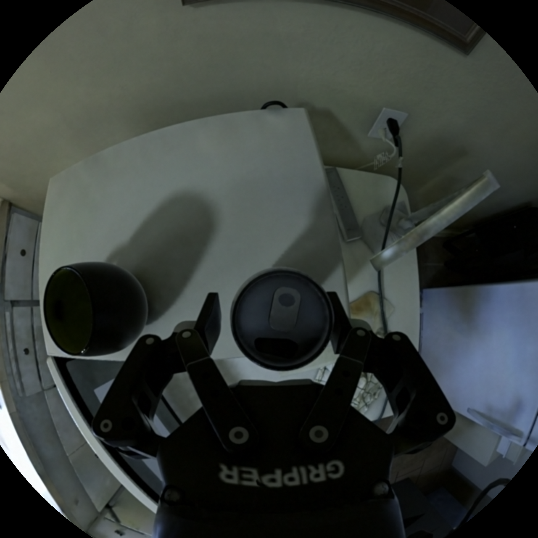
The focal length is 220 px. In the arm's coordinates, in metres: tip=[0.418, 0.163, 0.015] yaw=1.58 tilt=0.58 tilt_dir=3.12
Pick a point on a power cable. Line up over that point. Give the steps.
Power cable: pixel (390, 215)
Going straight down, the gripper lands at: (269, 295)
Error right in the image ≈ 0.285 m
Error up in the image ≈ 0.172 m
Image right, in the arm's axes = (cos(yaw), sin(yaw)) = (cos(1.58), sin(1.58)) = (-0.009, 1.000)
Image up, in the arm's axes = (-sin(yaw), cos(yaw)) = (-1.000, -0.009)
Move = error right * image right + error up * image up = 0.285 * (-0.009, 1.000) + 0.172 * (-1.000, -0.009) = (-0.175, 0.283) m
Goal = tip + move = (0.418, 0.163) + (-0.175, 0.283) = (0.243, 0.446) m
Distance to move = sqrt((-0.175)^2 + 0.283^2) = 0.333 m
Lined up already (within 0.02 m)? 0.333 >= 0.02, so no
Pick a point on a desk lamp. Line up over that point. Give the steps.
Desk lamp: pixel (461, 200)
Going straight down, the gripper lands at: (269, 295)
Error right in the image ≈ 0.332 m
Error up in the image ≈ 0.150 m
Image right, in the arm's axes = (cos(yaw), sin(yaw)) = (cos(1.58), sin(1.58)) = (-0.009, 1.000)
Image up, in the arm's axes = (-sin(yaw), cos(yaw)) = (-1.000, -0.009)
Move = error right * image right + error up * image up = 0.332 * (-0.009, 1.000) + 0.150 * (-1.000, -0.009) = (-0.153, 0.331) m
Goal = tip + move = (0.418, 0.163) + (-0.153, 0.331) = (0.265, 0.494) m
Distance to move = sqrt((-0.153)^2 + 0.331^2) = 0.365 m
Lined up already (within 0.02 m)? 0.365 >= 0.02, so no
